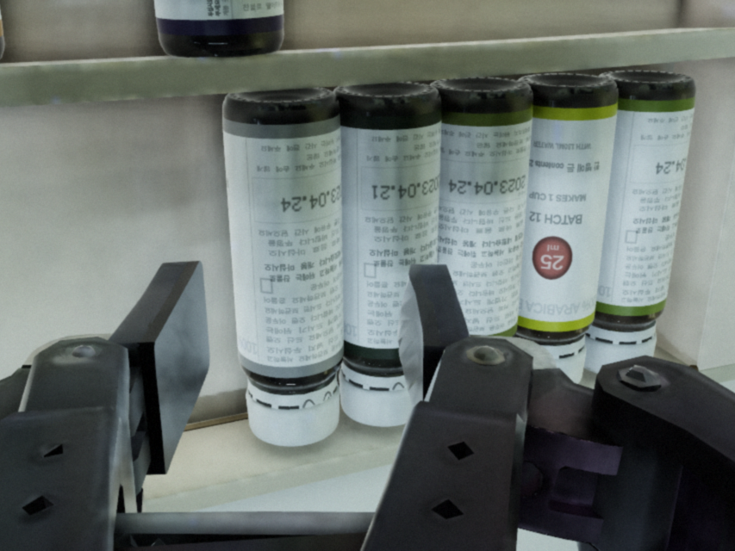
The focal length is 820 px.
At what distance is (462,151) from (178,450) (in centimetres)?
9.4

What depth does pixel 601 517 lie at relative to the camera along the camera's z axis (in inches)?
3.99

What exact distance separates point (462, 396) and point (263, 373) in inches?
3.56

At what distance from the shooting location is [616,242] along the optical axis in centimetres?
20.5

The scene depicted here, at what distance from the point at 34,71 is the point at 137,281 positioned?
5.8cm

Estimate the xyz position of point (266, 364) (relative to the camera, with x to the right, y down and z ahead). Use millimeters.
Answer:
(-22, 19, 177)

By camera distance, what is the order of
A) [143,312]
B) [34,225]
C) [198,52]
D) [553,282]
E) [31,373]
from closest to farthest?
[31,373], [143,312], [198,52], [34,225], [553,282]

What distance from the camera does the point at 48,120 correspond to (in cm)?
16.3

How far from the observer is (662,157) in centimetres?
19.6

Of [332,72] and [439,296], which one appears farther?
[332,72]

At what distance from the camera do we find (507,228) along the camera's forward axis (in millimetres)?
186

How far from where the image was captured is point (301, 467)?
185 mm

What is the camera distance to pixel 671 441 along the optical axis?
90mm

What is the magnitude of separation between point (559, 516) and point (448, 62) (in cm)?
9.8

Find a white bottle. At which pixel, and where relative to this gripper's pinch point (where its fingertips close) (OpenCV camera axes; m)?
(307, 281), offset (0.000, -0.005, 0.018)

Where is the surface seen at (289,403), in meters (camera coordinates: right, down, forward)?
(-0.017, 0.028, 0.181)

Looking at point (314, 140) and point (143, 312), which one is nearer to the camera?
point (143, 312)

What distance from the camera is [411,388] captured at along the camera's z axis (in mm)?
132
